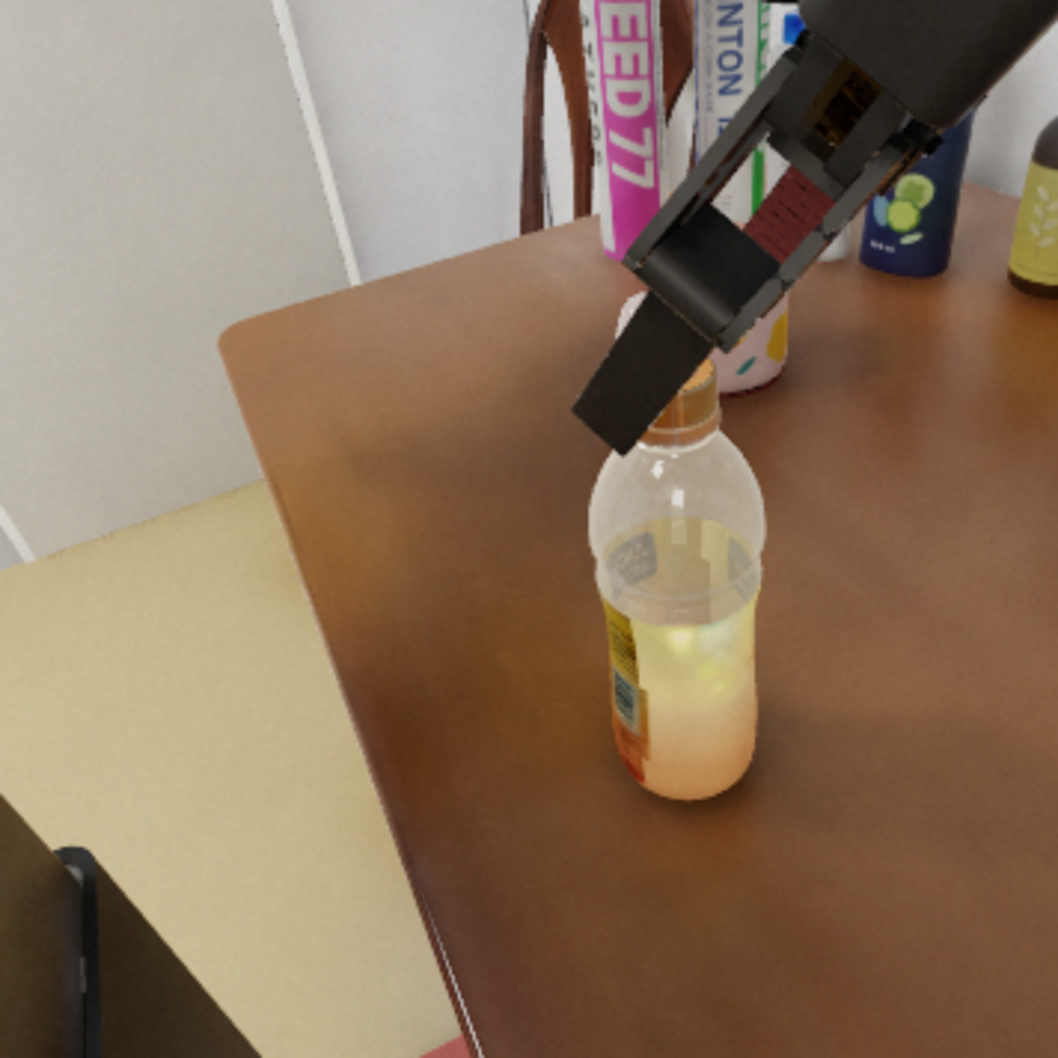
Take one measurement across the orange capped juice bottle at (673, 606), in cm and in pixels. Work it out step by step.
True size ≈ 5.9 cm
Endpoints: (606, 615), (757, 595)
Size in pixels = √((757 − 606)² + (615 − 595)²) = 152 px
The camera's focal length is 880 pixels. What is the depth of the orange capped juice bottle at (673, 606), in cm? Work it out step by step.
Distance = focal length × true size ÷ size in pixels = 880 × 5.9 ÷ 152 = 34.2 cm
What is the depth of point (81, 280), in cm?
168.0
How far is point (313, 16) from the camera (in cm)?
161.0
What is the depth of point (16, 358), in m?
1.705
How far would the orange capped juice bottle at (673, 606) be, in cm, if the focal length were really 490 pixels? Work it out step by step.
Distance = focal length × true size ÷ size in pixels = 490 × 5.9 ÷ 152 = 19.0 cm
